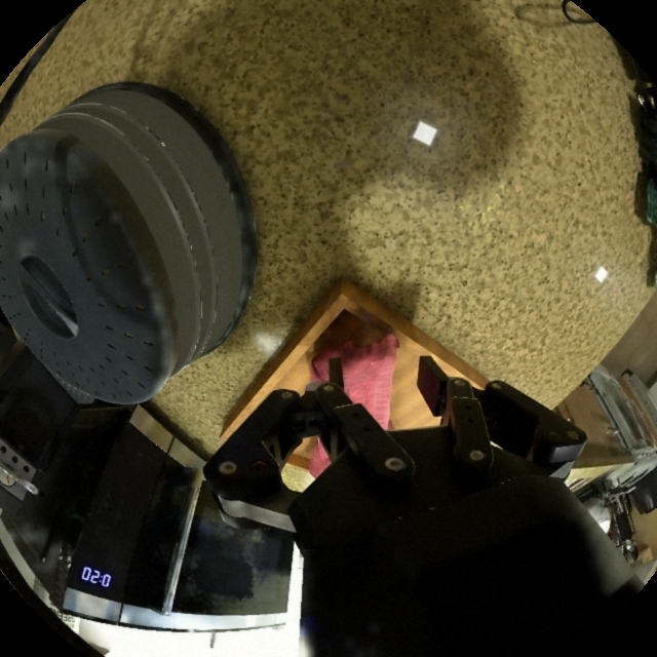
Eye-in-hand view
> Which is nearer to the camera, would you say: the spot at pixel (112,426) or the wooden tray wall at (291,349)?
Going with the wooden tray wall at (291,349).
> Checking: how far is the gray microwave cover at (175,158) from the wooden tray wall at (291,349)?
Just about 15.5 cm.
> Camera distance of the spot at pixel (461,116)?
Depth: 12.1 cm.
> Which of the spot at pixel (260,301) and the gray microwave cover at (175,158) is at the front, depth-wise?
The gray microwave cover at (175,158) sits closer.
